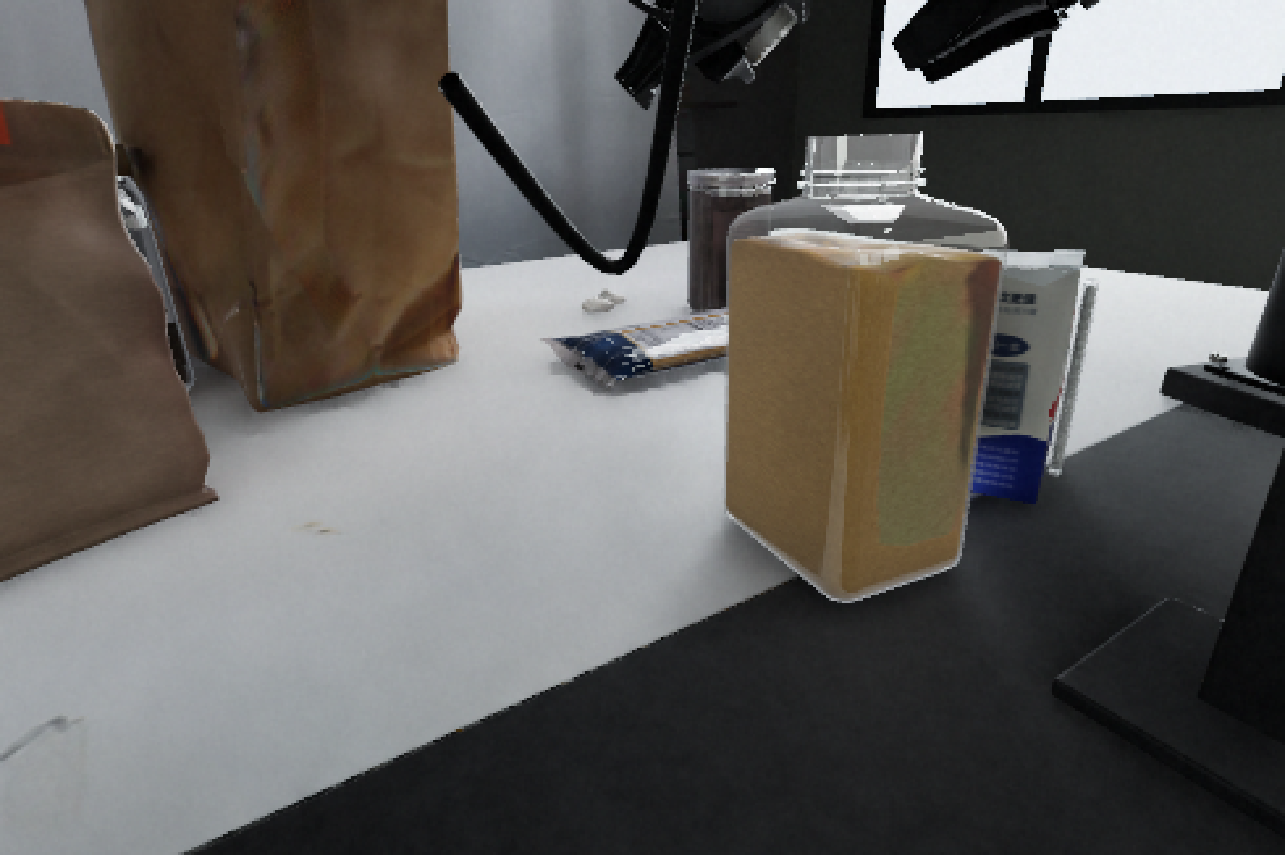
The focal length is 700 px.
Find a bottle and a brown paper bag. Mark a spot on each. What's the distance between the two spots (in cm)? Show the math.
Bottle: pixel (861, 507), depth ≈ 22.4 cm
Brown paper bag: pixel (247, 190), depth ≈ 39.6 cm
Offset in the image plane ≈ 32.6 cm
Depth offset = 39.6 - 22.4 = 17.2 cm
Straight-line distance = √(offset in the image plane² + depth offset²) = √(32.6² + 17.2²) = 36.9 cm
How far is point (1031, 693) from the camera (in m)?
0.202
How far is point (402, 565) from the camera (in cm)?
27.2
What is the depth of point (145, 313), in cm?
29.5
